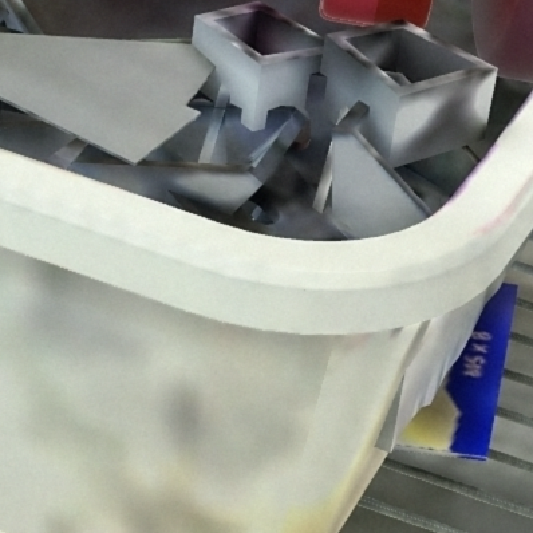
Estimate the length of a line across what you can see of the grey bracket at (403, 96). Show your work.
Physical span: about 4.8 cm
Edge pixels: (322, 55), (484, 138)
Span in the image = sqrt((484 - 322)^2 + (138 - 55)^2) = 182 px
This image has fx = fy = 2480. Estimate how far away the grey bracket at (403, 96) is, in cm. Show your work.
Depth = focal length * physical span / span in the image = 2480 * 4.8 / 182 = 65.4 cm
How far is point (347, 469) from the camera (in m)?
0.654
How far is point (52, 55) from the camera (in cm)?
63.2
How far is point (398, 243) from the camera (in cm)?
59.4
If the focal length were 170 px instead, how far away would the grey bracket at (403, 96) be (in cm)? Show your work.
Depth = focal length * physical span / span in the image = 170 * 4.8 / 182 = 4.5 cm
